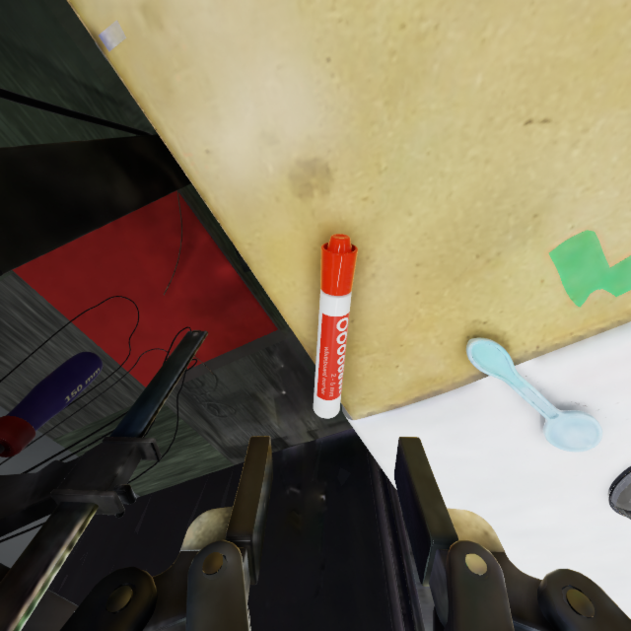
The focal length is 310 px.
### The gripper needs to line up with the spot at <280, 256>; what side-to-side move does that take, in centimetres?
Probably 2.6 cm left.

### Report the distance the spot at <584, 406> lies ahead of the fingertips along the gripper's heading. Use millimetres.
About 91 mm along the axis.

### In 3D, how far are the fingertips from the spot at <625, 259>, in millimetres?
Approximately 184 mm.

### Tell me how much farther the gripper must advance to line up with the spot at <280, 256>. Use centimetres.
7.4 cm or so.

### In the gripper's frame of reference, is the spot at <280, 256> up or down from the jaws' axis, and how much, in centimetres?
The gripper should go 5.9 cm up.

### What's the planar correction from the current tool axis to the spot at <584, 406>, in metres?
Move 0.186 m right and 0.053 m down.

